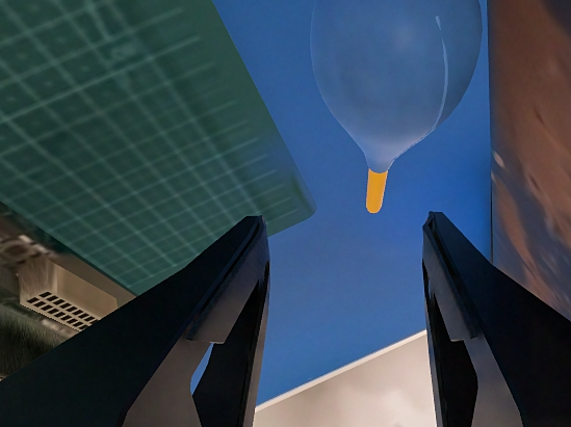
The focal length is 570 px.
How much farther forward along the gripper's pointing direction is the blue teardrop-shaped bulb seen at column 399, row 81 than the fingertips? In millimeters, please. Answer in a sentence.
To be level with the blue teardrop-shaped bulb seen at column 399, row 81, the gripper must still advance 17 mm.
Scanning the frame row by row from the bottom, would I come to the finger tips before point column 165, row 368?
No.
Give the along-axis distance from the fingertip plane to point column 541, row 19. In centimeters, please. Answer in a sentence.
To be level with point column 541, row 19, the gripper must still advance 4.1 cm.
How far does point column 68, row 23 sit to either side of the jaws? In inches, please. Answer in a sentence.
The lateral move that lines the hand up with point column 68, row 23 is 2.7 in left.
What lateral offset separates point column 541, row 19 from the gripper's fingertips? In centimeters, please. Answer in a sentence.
Centering the tool tip on point column 541, row 19 calls for a sideways translation of 5.1 cm right.
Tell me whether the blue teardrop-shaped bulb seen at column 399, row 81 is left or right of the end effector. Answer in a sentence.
The blue teardrop-shaped bulb seen at column 399, row 81 lies to the gripper's right.
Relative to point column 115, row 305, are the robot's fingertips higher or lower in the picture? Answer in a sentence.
In the picture, the robot's fingertips appear higher than point column 115, row 305.
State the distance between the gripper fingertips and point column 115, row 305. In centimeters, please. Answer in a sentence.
The distance from the fingertips to point column 115, row 305 is 12.1 cm.
